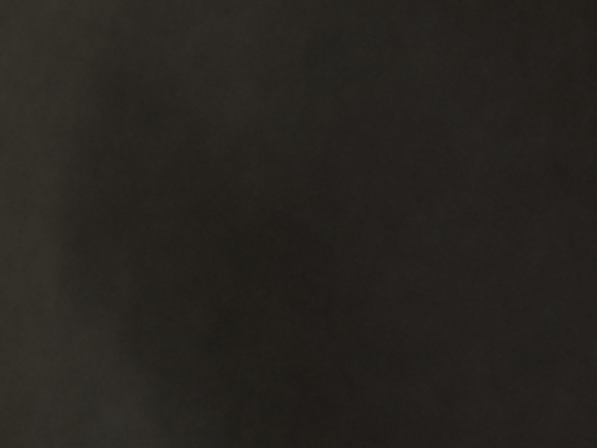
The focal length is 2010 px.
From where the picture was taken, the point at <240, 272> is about 16.8 centimetres away.
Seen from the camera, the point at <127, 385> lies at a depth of 17.1 centimetres.
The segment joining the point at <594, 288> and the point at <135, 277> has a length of 3.9 centimetres.
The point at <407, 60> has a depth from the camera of 16.4 centimetres.
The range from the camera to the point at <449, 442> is 16.3 centimetres.
